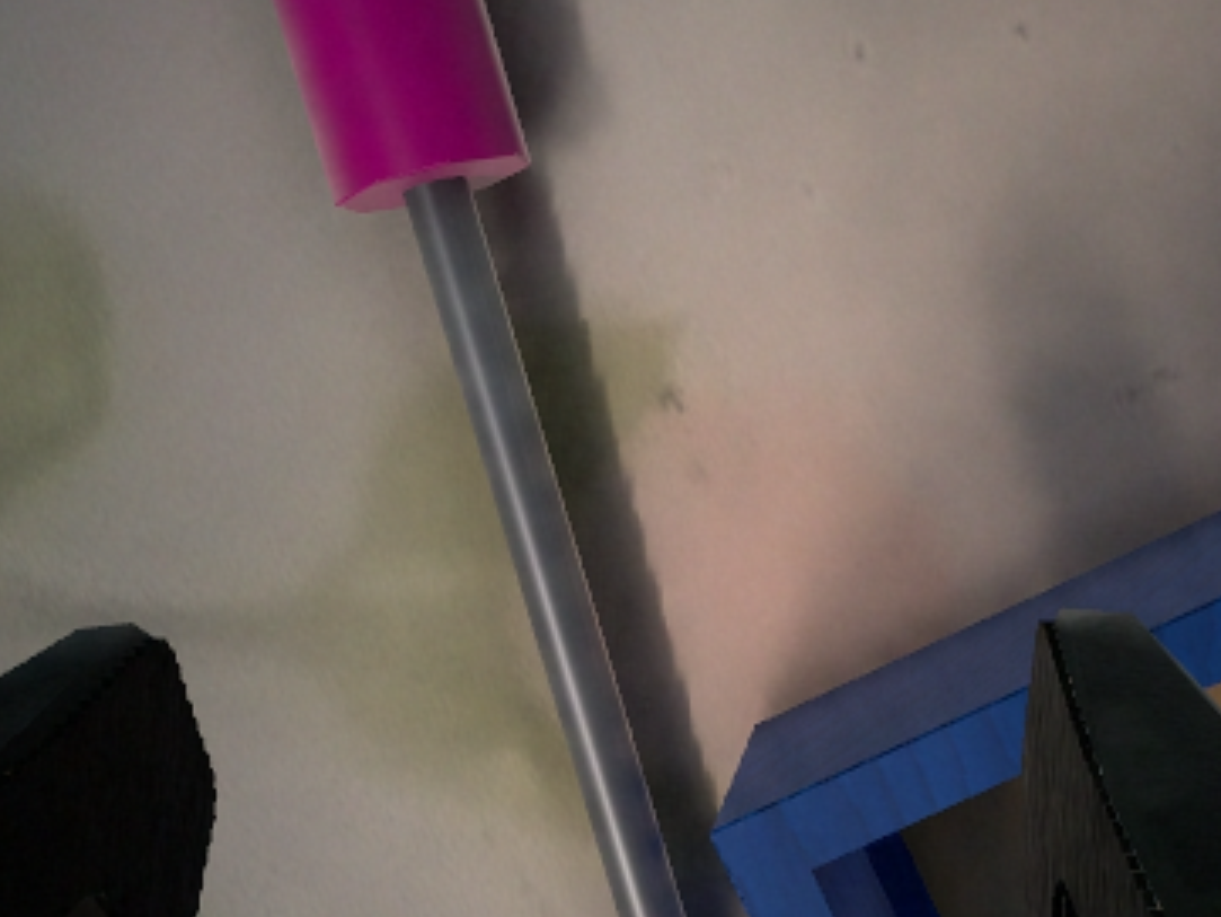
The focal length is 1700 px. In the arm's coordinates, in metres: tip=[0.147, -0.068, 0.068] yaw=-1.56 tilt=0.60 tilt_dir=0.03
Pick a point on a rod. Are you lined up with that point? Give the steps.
Rod: pixel (373, 55)
Where the gripper would land, going straight down: (751, 562)
Gap right in the image ≈ -0.033 m
Gap up in the image ≈ 0.048 m
Image right, in the arm's axes = (cos(yaw), sin(yaw)) = (cos(-1.56), sin(-1.56)) = (0.011, -1.000)
Image up, in the arm's axes = (-sin(yaw), cos(yaw)) = (1.000, 0.011)
Move = gap right × image right + gap up × image up = -0.033 × (0.011, -1.000) + 0.048 × (1.000, 0.011) = (0.048, 0.034) m
Target = tip + move = (0.147, -0.068) + (0.048, 0.034) = (0.195, -0.034) m
Distance to move = √(0.048² + 0.034²) = 0.059 m
Lined up (within 0.02 m)? 0.059 ≥ 0.02, so no
